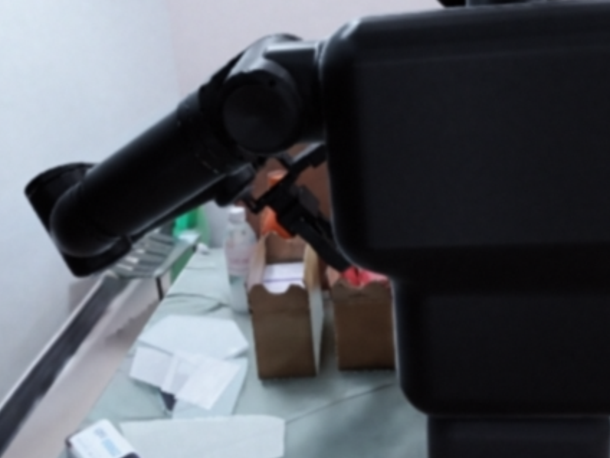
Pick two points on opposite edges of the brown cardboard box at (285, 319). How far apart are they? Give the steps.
Actual size ≈ 29.2 cm
Edge pixels: (277, 233), (292, 378)
Size in the image = √((292 − 277)² + (378 − 233)²) = 146 px
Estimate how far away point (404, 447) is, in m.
1.01
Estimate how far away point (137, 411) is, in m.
1.15
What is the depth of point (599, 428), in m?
0.63
